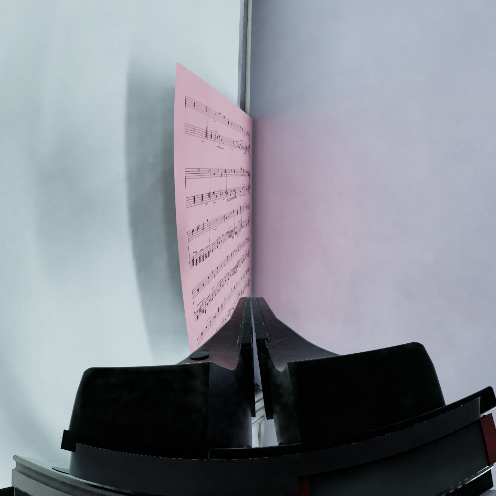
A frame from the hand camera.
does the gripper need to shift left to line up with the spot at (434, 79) No
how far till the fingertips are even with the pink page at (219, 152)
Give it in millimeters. Looks like 144 mm.
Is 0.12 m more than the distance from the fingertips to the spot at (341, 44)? No
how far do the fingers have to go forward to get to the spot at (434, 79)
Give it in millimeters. It's 128 mm.
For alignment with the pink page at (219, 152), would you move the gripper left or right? I'd say left.
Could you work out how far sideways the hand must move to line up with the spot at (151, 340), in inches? Roughly 4.3 in left.
